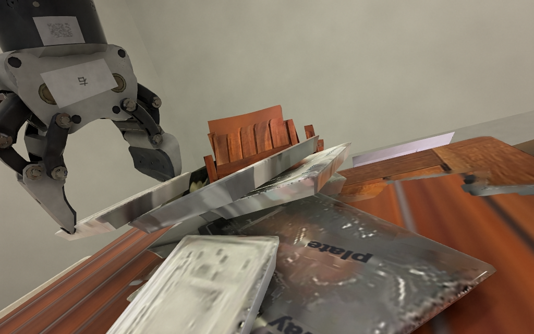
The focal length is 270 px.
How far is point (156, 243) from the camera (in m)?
0.20
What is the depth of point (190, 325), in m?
0.10
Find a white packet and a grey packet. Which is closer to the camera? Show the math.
White packet: at (124, 214), depth: about 15.8 cm
Grey packet: at (206, 198), depth: about 12.7 cm
Depths: 12.7 < 15.8
Closer: grey packet
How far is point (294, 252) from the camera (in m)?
0.13
